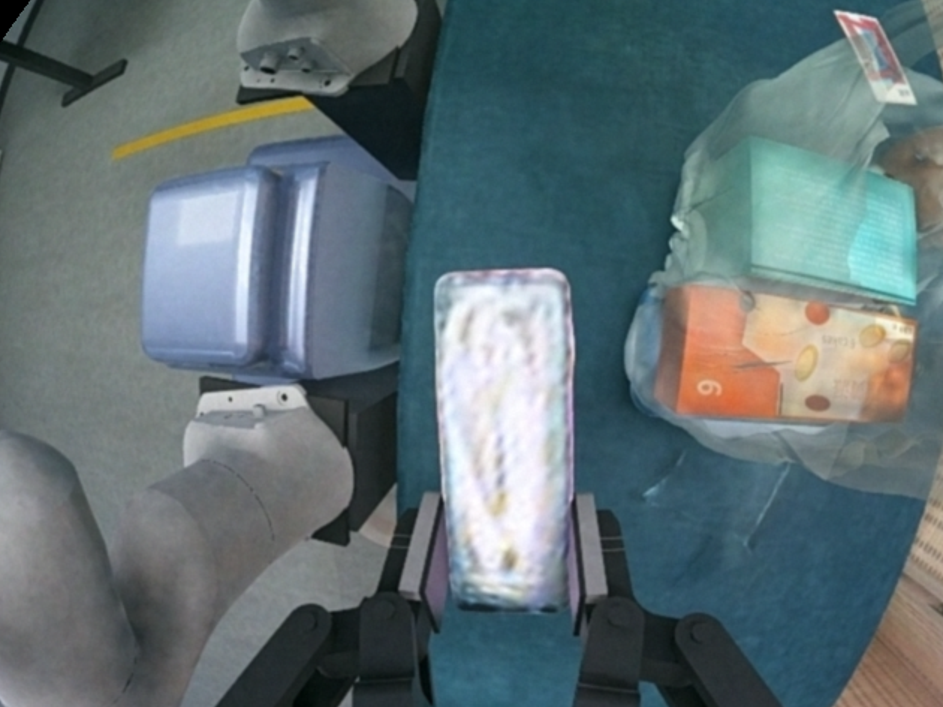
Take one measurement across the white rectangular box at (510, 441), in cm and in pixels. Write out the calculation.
Physical size ≈ 3.5 cm
Opposite edges: (440, 443), (573, 440)
Size in the image = sqrt((573 - 440)^2 + (443 - 440)^2) = 133 px
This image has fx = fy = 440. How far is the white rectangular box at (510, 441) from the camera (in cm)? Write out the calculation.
Depth = focal length * physical size / size in the image = 440 * 3.5 / 133 = 11.6 cm
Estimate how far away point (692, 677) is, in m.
0.074
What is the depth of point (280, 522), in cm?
30.6
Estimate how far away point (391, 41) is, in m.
0.335
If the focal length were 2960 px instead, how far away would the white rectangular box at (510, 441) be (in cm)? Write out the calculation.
Depth = focal length * physical size / size in the image = 2960 * 3.5 / 133 = 77.9 cm
